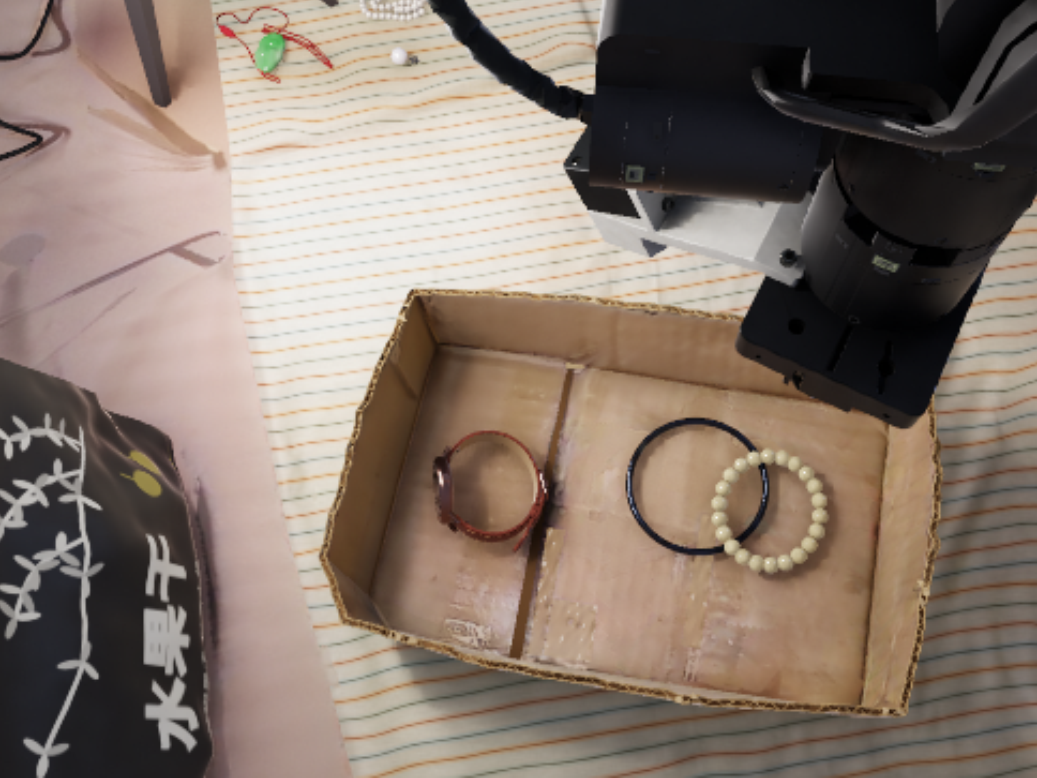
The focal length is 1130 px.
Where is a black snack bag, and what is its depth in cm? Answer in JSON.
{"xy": [11, 547], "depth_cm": 46.3}
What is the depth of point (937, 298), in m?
0.35
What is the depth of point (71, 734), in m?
0.45
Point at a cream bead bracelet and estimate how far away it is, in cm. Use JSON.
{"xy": [735, 551], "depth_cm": 52.9}
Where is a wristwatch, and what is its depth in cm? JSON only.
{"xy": [442, 500], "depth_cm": 53.1}
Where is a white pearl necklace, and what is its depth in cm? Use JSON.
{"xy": [384, 16], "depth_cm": 68.9}
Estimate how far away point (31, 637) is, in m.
0.45
